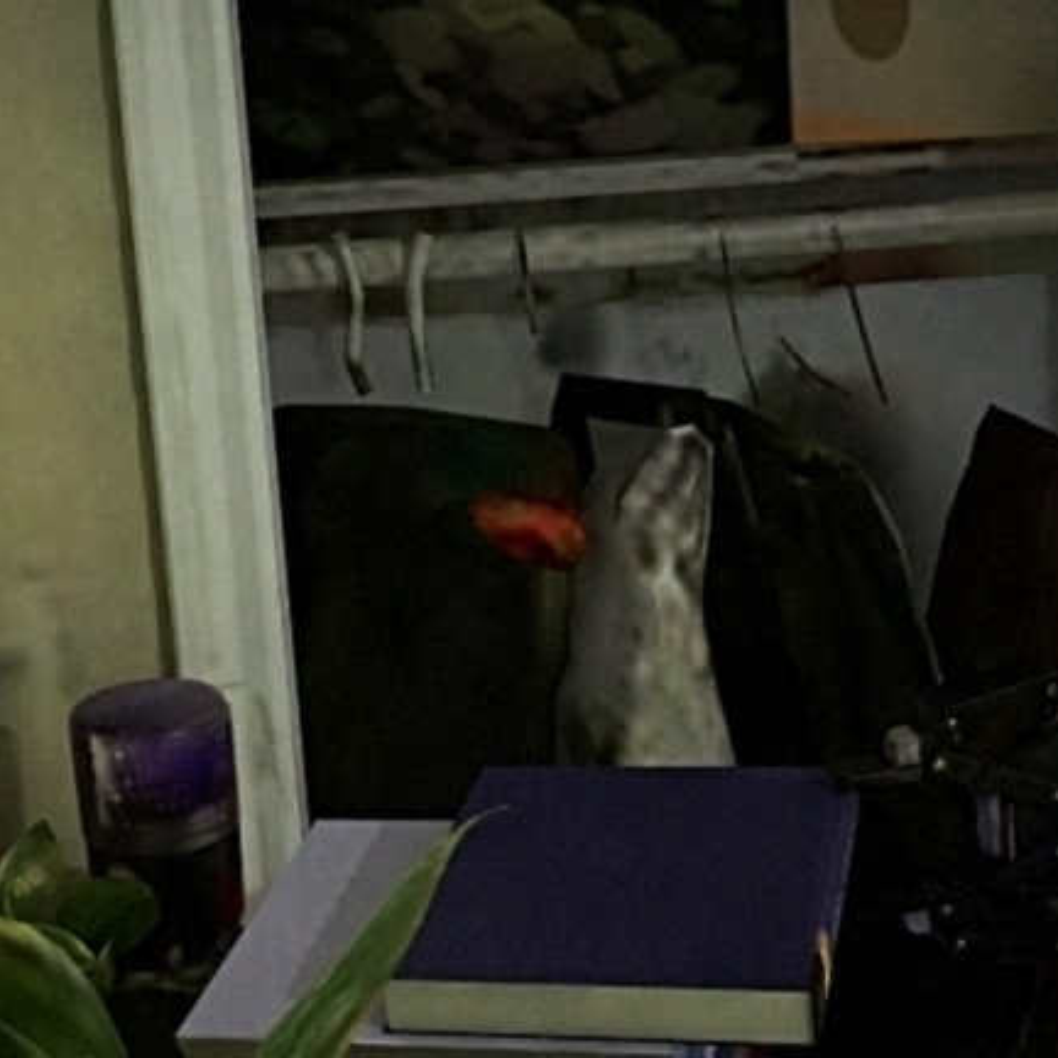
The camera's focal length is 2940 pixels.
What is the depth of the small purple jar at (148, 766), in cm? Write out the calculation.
Physical size ≈ 8.3 cm
Endpoints: (73, 774), (234, 759)
Size in pixels = sqrt((234 - 73)^2 + (774 - 759)^2) = 162 px
Distance from the camera = focal length * physical size / size in pixels = 2940 * 8.3 / 162 = 150.6 cm
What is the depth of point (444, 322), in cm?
241.8
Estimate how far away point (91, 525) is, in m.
1.703
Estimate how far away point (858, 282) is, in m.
2.412
